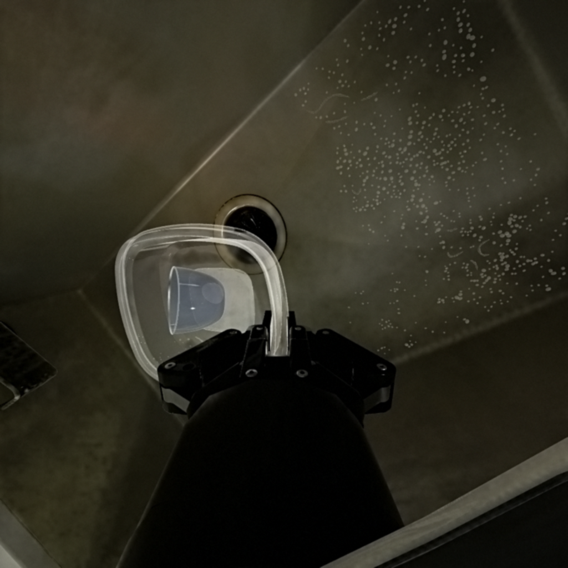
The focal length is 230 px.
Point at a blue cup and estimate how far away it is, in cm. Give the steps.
Location: (189, 298)
Edge pixels: (196, 270), (196, 330)
Size in the image = 330 - 270 = 60 px
True size ≈ 5.6 cm
Depth = focal length × true size / size in the image = 230 × 5.6 / 60 = 21.5 cm
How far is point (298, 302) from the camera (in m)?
0.351
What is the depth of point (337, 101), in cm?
27.0
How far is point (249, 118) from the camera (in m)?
0.291
